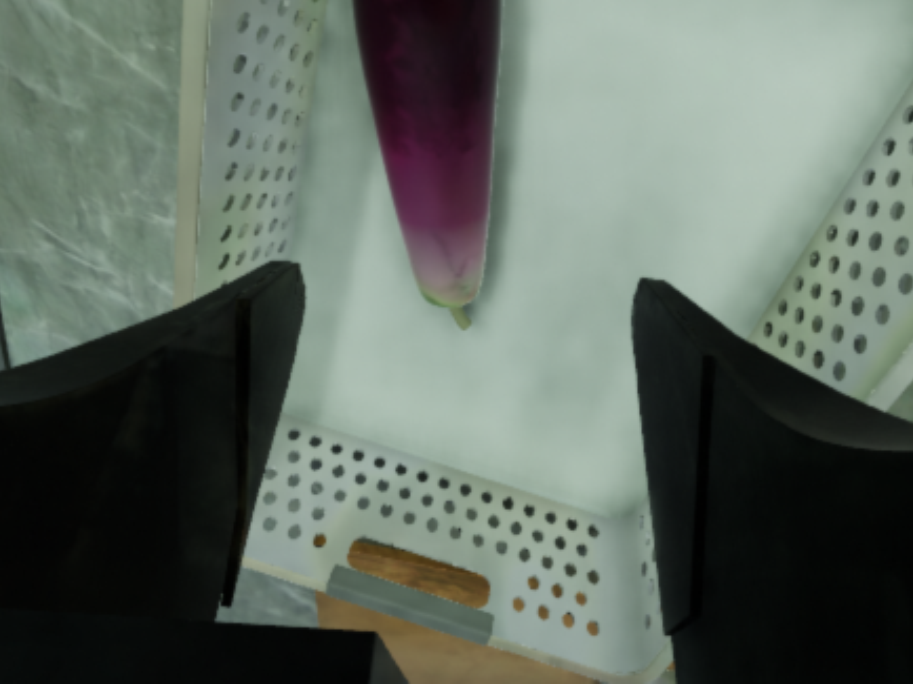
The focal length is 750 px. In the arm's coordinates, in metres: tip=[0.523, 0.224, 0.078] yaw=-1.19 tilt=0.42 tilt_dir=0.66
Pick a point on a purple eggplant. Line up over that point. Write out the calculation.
Purple eggplant: pixel (436, 91)
Going straight down, the gripper lands at: (535, 56)
Offset right in the picture: about -0.025 m
Offset up in the picture: about -0.002 m
Picture right, in the arm's axes = (cos(yaw), sin(yaw)) = (cos(-1.19), sin(-1.19)) = (0.372, -0.928)
Picture up, in the arm's axes = (-sin(yaw), cos(yaw)) = (0.928, 0.372)
Move = offset right * picture right + offset up * picture up = -0.025 * (0.372, -0.928) + (-0.002) * (0.928, 0.372) = (-0.011, 0.022) m
Goal = tip + move = (0.523, 0.224) + (-0.011, 0.022) = (0.512, 0.246) m
Distance to move = sqrt((-0.011)^2 + 0.022^2) = 0.025 m
Lined up before moving (within 0.02 m)? 0.025 >= 0.02, so no
